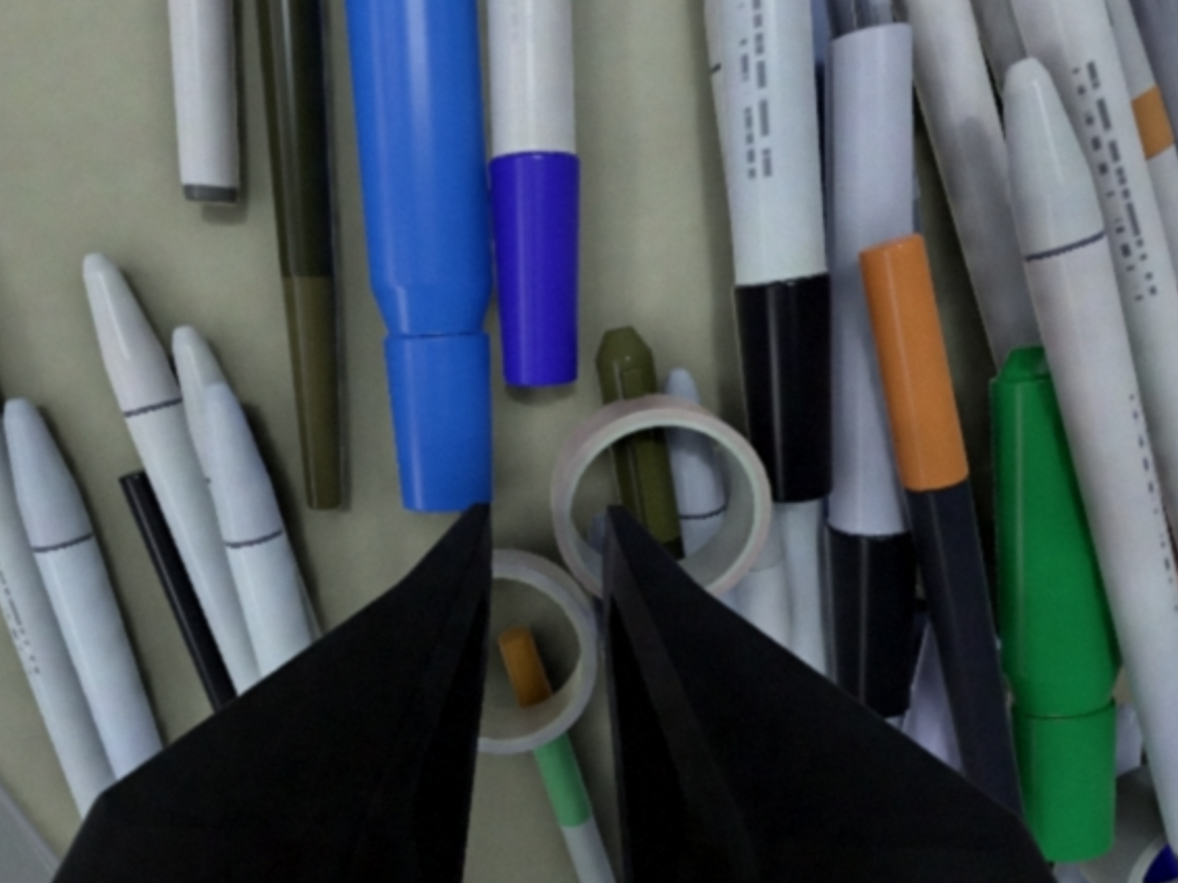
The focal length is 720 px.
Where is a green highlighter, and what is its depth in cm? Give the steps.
Pixel: (1050, 626)
Edges: (991, 380), (1075, 716)
Size in pixels = √((1075 - 991)² + (716 - 380)²) = 346 px
Actual size ≈ 7.7 cm
Depth = focal length · actual size / size in pixels = 720 · 7.7 / 346 = 16.0 cm
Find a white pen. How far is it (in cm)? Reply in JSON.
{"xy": [1085, 366], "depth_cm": 13.1}
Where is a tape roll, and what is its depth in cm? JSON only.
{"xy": [746, 478], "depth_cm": 14.1}
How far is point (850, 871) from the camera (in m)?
0.04
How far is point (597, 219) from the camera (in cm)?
15.4
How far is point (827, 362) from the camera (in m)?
0.14
